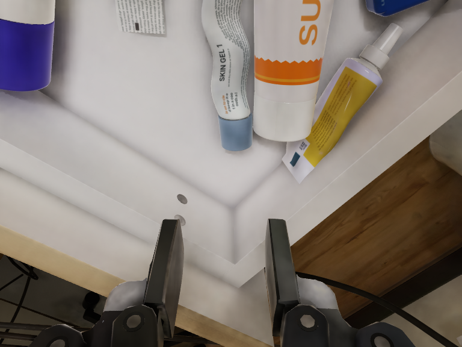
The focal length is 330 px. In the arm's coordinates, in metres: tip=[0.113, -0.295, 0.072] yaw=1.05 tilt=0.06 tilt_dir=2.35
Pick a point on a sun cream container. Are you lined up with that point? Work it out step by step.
Sun cream container: at (286, 76)
Where the gripper would land: (224, 146)
Error right in the image ≈ 0.030 m
Error up in the image ≈ 0.047 m
Image right, in the arm's axes = (cos(yaw), sin(yaw)) = (cos(1.05), sin(1.05)) = (0.498, 0.867)
Image up, in the arm's axes = (-sin(yaw), cos(yaw)) = (-0.867, 0.498)
Move = error right × image right + error up × image up = 0.030 × (0.498, 0.867) + 0.047 × (-0.867, 0.498) = (-0.026, 0.049) m
Target = tip + move = (0.113, -0.295) + (-0.026, 0.049) = (0.087, -0.246) m
Distance to move = √((-0.026)² + 0.049²) = 0.055 m
Lined up (within 0.02 m)? 0.055 ≥ 0.02, so no
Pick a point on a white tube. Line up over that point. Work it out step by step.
White tube: at (230, 47)
Where the gripper would land: (224, 146)
Error right in the image ≈ 0.004 m
Error up in the image ≈ 0.056 m
Image right, in the arm's axes = (cos(yaw), sin(yaw)) = (cos(1.05), sin(1.05)) = (0.498, 0.867)
Image up, in the arm's axes = (-sin(yaw), cos(yaw)) = (-0.867, 0.498)
Move = error right × image right + error up × image up = 0.004 × (0.498, 0.867) + 0.056 × (-0.867, 0.498) = (-0.047, 0.031) m
Target = tip + move = (0.113, -0.295) + (-0.047, 0.031) = (0.066, -0.264) m
Distance to move = √((-0.047)² + 0.031²) = 0.056 m
Lined up before moving (within 0.02 m)? 0.056 ≥ 0.02, so no
